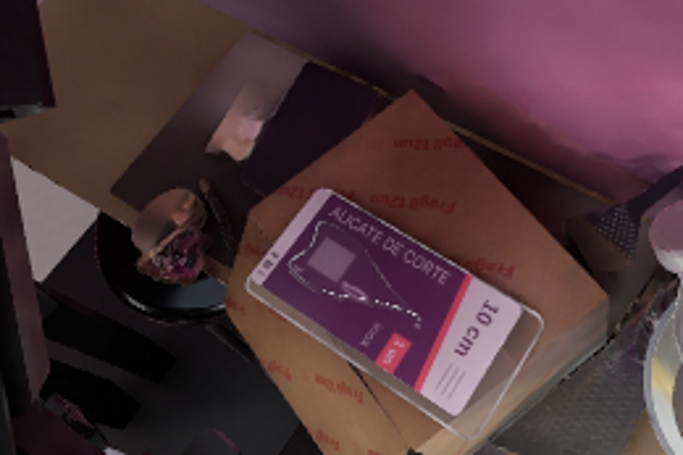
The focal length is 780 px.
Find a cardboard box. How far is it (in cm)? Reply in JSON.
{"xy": [437, 211], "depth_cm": 57.3}
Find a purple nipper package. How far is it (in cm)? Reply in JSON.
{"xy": [421, 335], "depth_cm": 52.5}
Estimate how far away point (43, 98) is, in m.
0.284
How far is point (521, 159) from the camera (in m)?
0.730
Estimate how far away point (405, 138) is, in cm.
60.4
